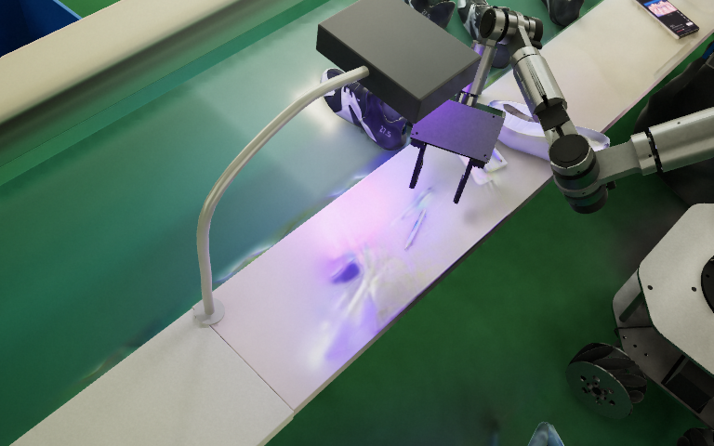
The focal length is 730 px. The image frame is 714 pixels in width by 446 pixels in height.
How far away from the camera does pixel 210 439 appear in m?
1.057

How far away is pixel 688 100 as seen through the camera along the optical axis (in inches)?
88.26

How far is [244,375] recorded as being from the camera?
1.118 metres

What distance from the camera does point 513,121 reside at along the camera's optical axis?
4.805 ft

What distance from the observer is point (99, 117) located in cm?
139.4

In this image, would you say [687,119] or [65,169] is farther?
[65,169]

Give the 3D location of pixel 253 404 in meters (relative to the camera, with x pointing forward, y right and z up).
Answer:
(1.093, -0.155, -0.272)

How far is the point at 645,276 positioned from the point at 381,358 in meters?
0.678

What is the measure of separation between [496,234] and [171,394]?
129.4cm

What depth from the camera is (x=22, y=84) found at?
1404mm

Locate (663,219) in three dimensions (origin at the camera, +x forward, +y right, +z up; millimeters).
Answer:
(2267, 951, 10)

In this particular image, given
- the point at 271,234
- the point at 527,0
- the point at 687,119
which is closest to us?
the point at 687,119

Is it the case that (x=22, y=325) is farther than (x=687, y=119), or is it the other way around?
(x=22, y=325)

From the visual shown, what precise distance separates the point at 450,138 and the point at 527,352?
0.907 m

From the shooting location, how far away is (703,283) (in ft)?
5.670

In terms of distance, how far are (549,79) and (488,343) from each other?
40.23 inches

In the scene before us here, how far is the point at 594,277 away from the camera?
2.112 m
